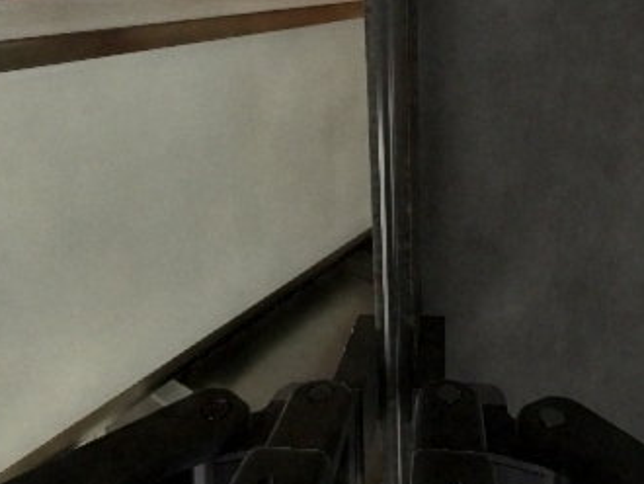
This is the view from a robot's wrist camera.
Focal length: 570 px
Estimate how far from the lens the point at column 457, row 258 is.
161 mm
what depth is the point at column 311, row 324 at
1440 mm
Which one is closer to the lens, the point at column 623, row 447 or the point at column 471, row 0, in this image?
the point at column 623, row 447
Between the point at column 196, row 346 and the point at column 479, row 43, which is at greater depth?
the point at column 196, row 346
